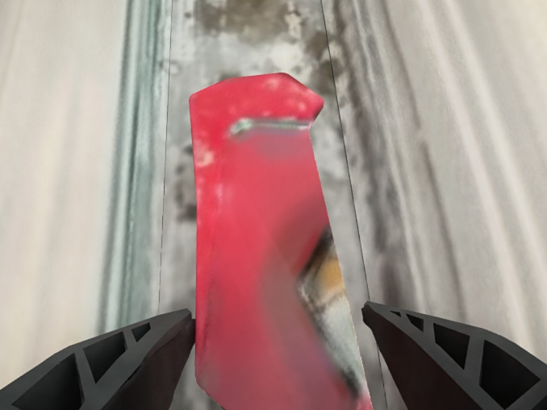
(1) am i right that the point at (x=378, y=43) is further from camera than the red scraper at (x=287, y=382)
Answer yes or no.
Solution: Yes.
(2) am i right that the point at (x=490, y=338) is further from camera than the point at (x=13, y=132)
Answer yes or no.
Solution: No.
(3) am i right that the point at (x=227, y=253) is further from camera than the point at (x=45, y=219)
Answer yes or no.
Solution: No.
